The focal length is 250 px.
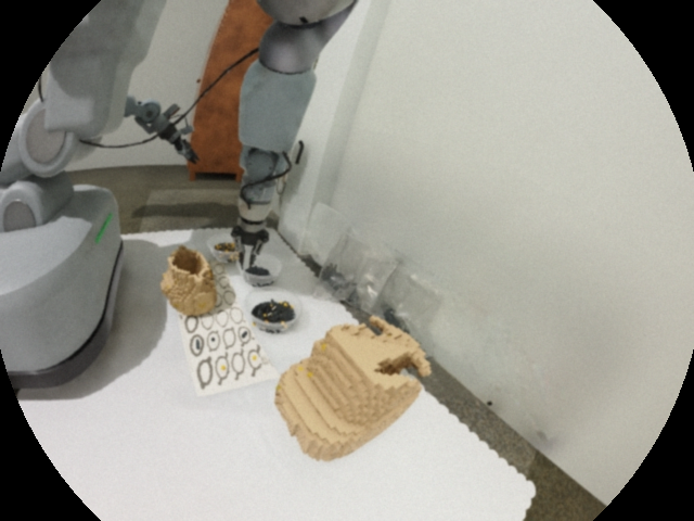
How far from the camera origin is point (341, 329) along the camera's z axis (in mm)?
352

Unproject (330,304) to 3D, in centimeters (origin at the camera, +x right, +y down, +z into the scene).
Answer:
(-5.1, 13.3, 74.0)

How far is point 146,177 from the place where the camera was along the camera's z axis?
1383 millimetres

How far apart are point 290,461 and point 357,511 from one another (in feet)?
0.468

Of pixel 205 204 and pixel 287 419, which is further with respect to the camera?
pixel 205 204

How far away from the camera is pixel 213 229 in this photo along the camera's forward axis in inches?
37.57

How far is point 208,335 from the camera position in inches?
19.29

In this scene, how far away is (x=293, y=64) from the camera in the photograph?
0.208 metres

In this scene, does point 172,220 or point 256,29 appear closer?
point 172,220

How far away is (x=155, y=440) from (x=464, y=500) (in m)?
0.563

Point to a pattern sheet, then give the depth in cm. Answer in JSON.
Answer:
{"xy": [243, 373], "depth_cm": 43.8}

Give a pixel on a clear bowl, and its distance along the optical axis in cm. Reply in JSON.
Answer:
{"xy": [262, 292], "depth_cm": 62.7}

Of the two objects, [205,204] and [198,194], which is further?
[198,194]

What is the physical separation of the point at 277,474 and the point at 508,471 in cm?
48.7

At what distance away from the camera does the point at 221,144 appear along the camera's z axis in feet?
4.974

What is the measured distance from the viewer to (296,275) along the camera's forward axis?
2.731ft

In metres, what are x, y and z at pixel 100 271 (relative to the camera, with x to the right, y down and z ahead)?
(-0.495, 0.023, 0.317)

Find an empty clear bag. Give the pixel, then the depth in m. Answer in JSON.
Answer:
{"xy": [321, 223], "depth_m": 0.874}

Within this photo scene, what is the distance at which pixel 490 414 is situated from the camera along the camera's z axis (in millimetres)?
473

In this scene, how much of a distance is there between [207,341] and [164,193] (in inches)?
47.81
